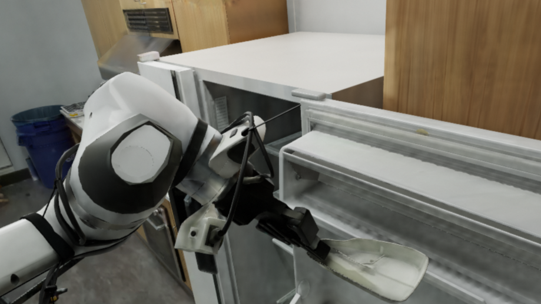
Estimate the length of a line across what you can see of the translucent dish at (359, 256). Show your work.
Physical size ≈ 12.6 cm
Opposite edges: (331, 239), (418, 285)
Size in pixels = √((418 − 331)² + (285 − 239)²) = 98 px
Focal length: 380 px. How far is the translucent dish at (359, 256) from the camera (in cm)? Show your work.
Distance = focal length × physical size / size in pixels = 380 × 12.6 / 98 = 48.9 cm
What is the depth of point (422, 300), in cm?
67.5
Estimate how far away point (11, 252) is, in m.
0.374
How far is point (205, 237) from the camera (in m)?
0.387
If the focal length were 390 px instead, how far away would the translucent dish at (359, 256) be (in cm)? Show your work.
Distance = focal length × physical size / size in pixels = 390 × 12.6 / 98 = 50.1 cm
